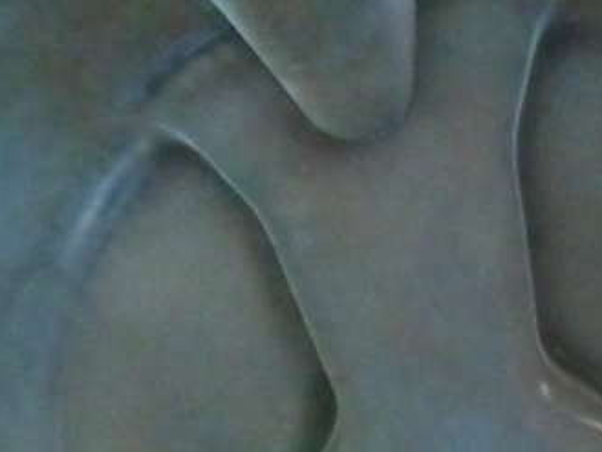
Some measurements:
which one is more distant the spot at pixel x=361, y=64 or the spot at pixel x=354, y=266
Answer: spot at pixel x=354, y=266
which one is more distant the spot at pixel x=403, y=169 or the spot at pixel x=207, y=209
Answer: spot at pixel x=207, y=209
which one is more distant the spot at pixel x=59, y=390 or the spot at pixel x=372, y=72
Answer: spot at pixel x=59, y=390
What's the distance to the spot at pixel x=213, y=207 from the camera position, in millimeters? Digits only.
Answer: 132
